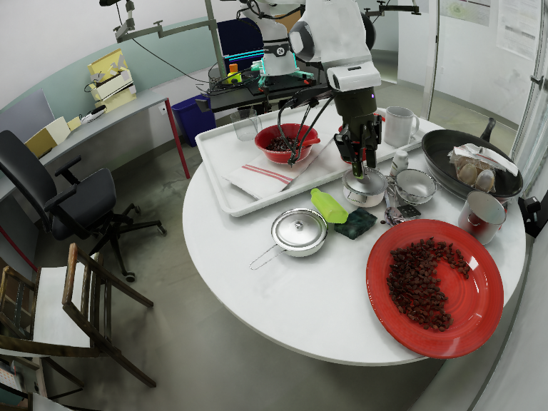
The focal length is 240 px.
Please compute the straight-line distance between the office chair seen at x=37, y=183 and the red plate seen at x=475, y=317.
I get 187.2 cm.

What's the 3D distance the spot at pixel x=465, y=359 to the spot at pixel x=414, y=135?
Best guess: 74.2 cm.

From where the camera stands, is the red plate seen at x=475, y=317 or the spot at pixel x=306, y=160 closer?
The red plate seen at x=475, y=317 is nearer.

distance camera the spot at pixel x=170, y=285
Somewhere near 121.9 cm.

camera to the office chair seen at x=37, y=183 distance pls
Maybe 95.8 cm.

